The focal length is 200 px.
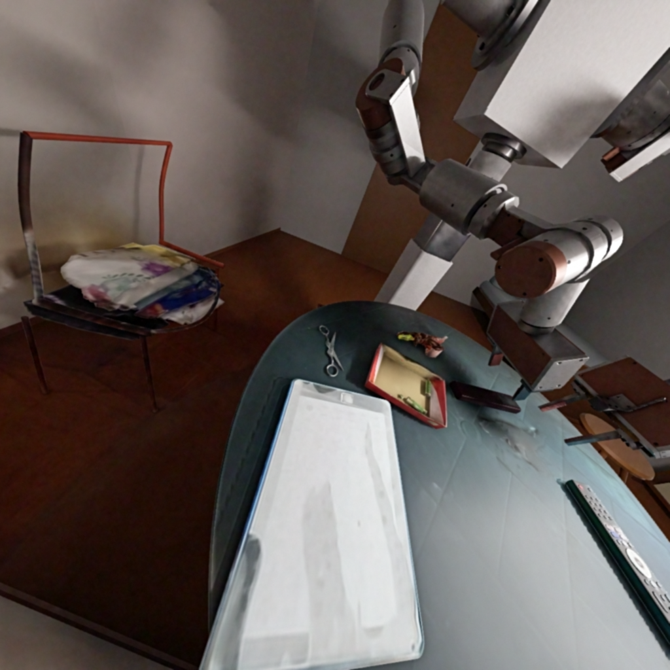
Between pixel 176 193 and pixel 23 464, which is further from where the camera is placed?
pixel 176 193

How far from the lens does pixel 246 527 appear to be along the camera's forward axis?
0.198m

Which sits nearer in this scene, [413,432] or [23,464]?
[413,432]

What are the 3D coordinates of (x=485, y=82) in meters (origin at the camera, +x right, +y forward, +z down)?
(0.366, 0.486, -0.615)

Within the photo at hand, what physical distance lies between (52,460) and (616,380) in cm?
150.1

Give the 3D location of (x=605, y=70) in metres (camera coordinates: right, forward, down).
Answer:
(0.577, 0.425, -0.565)

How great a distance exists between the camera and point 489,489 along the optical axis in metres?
0.340

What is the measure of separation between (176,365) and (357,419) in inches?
41.50

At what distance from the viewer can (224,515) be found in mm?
211

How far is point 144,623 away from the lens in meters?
0.512

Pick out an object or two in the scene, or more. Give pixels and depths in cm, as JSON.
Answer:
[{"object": "chair", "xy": [28, 137], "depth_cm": 46.4}, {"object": "long dark maroon bar", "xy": [467, 394], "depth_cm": 47.0}, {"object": "remote control", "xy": [629, 561], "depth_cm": 31.7}, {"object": "white rectangular slab", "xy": [284, 600], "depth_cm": 17.6}, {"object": "flowered cloth", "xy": [104, 284], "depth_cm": 61.1}]

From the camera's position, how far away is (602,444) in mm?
1011

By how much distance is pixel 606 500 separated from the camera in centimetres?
41.8

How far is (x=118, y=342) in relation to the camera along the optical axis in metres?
0.965

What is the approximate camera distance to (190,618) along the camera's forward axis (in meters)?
0.539

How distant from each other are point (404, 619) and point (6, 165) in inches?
59.12

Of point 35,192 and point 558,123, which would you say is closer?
point 558,123

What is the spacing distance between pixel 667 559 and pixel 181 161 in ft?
7.280
